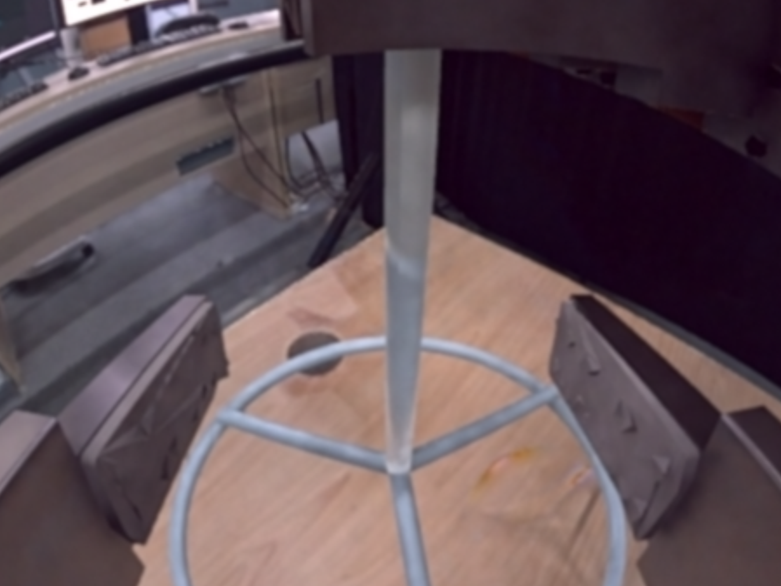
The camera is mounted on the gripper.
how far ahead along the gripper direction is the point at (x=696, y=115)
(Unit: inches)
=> Along where the gripper points, the separation between its tips and the point at (x=696, y=115) is 0.6 inches.
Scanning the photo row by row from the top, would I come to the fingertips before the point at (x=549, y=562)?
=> Yes.
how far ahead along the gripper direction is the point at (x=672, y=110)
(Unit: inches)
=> Along where the gripper points, the separation between its tips and the point at (x=672, y=110) is 0.8 inches.
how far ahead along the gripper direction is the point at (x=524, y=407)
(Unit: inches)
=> Along where the gripper points, the separation between its tips and the point at (x=524, y=407) is 1.5 inches.
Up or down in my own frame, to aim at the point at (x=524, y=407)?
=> In the wrist camera image, pointing straight at the point at (x=524, y=407) requires the gripper to move down.
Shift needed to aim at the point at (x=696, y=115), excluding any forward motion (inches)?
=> Along its own axes, the gripper should go toward the point at (x=696, y=115) by 2.5 inches right and 1.7 inches up.
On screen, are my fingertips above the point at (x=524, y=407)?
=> Yes.
